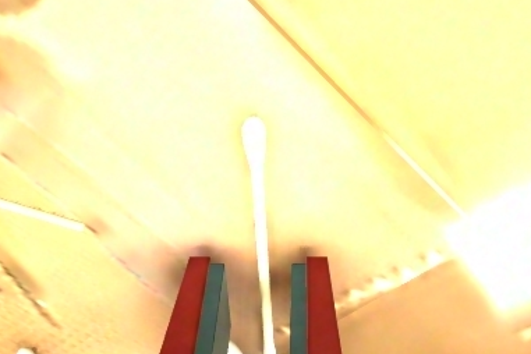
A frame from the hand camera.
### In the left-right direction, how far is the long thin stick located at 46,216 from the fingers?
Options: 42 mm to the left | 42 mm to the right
42 mm to the left

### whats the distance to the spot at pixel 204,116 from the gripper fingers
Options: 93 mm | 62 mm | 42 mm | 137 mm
42 mm

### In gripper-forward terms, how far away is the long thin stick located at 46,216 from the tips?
6 mm

